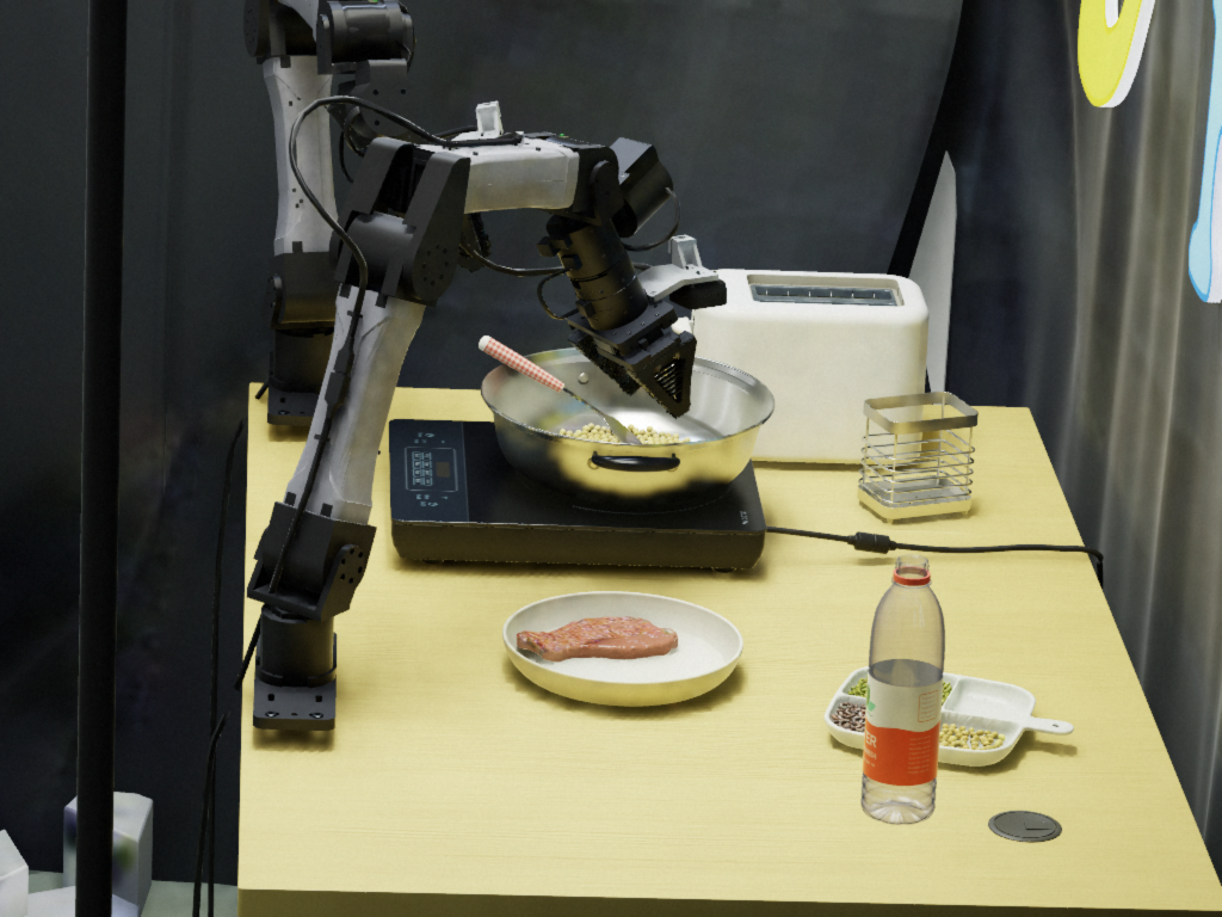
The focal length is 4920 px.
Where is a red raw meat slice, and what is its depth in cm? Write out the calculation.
Position in the image: (633, 639)
Opposite edges: (516, 641), (677, 636)
Size in the image = sqrt((677 - 516)^2 + (641 - 636)^2) = 161 px
Physical size ≈ 14.8 cm
Distance from the camera = focal length * physical size / size in the image = 4920 * 14.8 / 161 = 452.3 cm
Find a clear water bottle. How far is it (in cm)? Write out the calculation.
Position in the image: (905, 786)
Opposite edges: (896, 825), (912, 554)
Size in the image = sqrt((912 - 896)^2 + (825 - 554)^2) = 271 px
Physical size ≈ 22.5 cm
Distance from the camera = focal length * physical size / size in the image = 4920 * 22.5 / 271 = 408.5 cm
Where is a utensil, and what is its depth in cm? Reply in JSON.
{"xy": [622, 431], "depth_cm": 468.5}
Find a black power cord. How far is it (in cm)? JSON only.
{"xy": [863, 545], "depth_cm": 458.6}
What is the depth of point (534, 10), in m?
5.214
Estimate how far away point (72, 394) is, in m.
5.351
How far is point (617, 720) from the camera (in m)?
4.218
